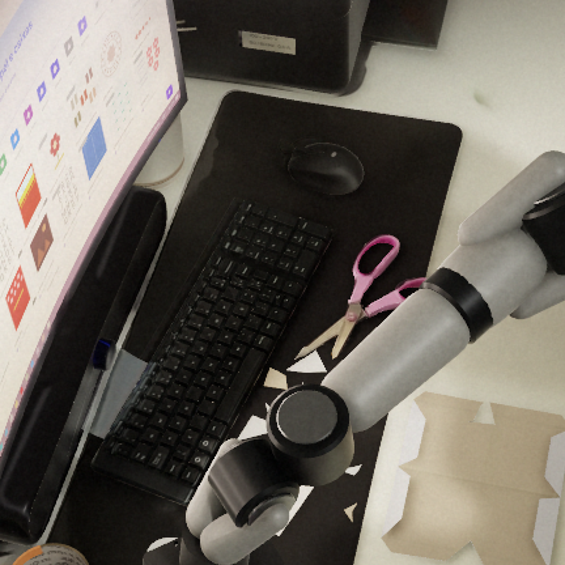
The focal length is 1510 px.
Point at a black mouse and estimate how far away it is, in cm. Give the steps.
Location: (322, 175)
Edges: (291, 156), (362, 179)
Size in pixels = √((362 - 291)² + (179 - 156)²) = 75 px
Physical size ≈ 8.4 cm
Distance from the camera = focal length × physical size / size in pixels = 1510 × 8.4 / 75 = 169.1 cm
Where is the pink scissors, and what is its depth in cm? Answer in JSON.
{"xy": [390, 301], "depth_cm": 156.1}
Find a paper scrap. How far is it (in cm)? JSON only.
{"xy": [305, 365], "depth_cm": 152.7}
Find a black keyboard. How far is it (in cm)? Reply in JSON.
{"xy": [156, 427], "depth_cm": 146.5}
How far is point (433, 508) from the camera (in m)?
1.436
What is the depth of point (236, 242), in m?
1.594
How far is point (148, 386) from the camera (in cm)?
149.2
